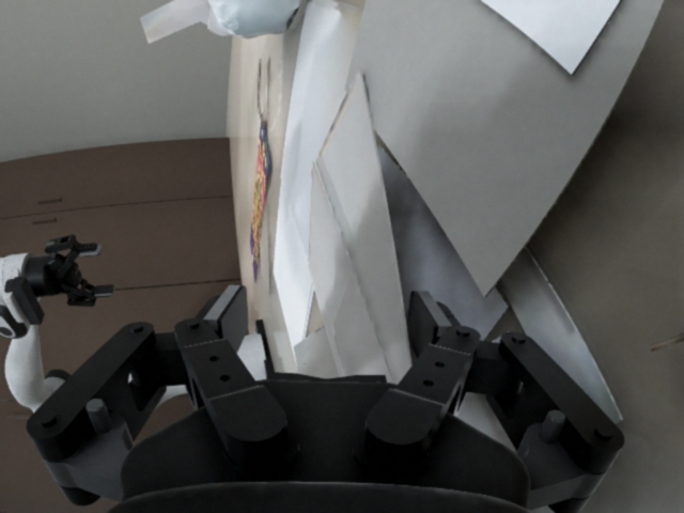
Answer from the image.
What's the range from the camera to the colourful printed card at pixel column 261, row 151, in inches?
25 inches.
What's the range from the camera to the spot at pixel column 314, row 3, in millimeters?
291 millimeters.
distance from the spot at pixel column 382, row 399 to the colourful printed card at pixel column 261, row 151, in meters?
0.64 meters.
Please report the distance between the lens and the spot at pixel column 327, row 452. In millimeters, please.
61 millimeters.
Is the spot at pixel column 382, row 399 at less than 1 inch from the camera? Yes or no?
No.
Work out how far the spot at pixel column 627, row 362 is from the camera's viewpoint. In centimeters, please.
7 centimeters.
